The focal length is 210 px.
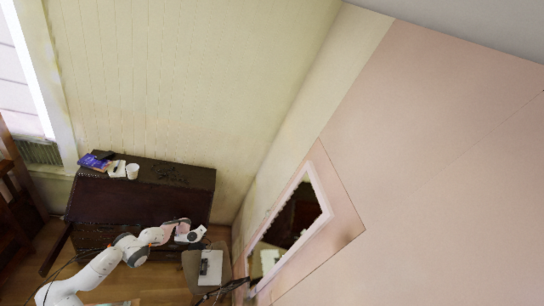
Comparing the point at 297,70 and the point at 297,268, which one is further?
the point at 297,70

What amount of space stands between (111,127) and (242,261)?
170.0cm

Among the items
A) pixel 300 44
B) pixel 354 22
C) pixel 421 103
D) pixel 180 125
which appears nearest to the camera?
pixel 421 103

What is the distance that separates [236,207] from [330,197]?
178.0 centimetres

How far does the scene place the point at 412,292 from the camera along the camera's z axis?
61.6cm

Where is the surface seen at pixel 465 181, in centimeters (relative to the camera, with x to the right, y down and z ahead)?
(51.8, 7.6, 55.1)

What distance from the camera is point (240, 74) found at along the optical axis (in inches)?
58.73

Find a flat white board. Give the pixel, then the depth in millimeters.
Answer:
(216, 256), 1998 millimeters

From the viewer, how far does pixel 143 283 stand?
2020mm

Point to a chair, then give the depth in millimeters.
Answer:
[189, 264], 1868 millimeters

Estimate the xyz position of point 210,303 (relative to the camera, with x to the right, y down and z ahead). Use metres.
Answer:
(-0.632, 1.539, 2.109)

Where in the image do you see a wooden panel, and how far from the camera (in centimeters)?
(105,195), 155.6 centimeters

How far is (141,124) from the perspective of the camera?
1.642 metres

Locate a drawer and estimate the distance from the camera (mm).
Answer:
[86, 235], 1642 mm

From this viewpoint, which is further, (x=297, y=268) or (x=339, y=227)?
(x=297, y=268)

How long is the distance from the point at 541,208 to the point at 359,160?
519mm

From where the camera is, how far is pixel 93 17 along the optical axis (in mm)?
1160

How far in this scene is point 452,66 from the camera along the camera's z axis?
63.5 cm

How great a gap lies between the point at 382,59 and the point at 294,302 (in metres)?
1.324

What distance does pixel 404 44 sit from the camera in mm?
812

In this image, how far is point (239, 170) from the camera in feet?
7.064
